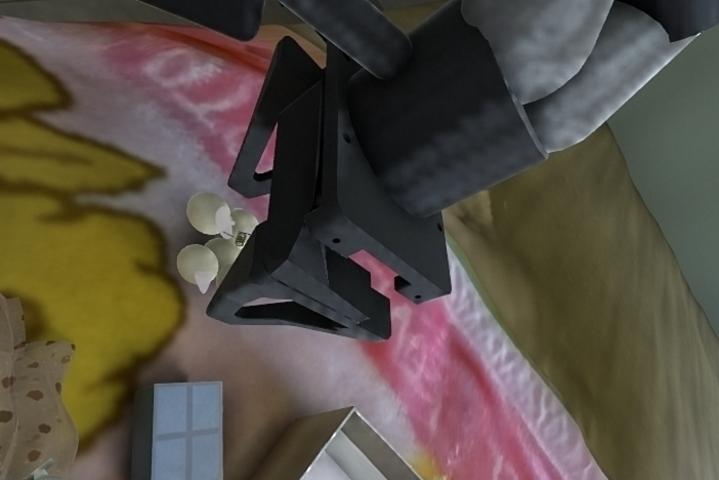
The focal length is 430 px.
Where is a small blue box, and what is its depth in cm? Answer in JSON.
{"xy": [177, 437], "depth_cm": 16.4}
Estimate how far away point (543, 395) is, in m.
0.411
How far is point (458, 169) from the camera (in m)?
0.132
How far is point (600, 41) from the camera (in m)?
0.120
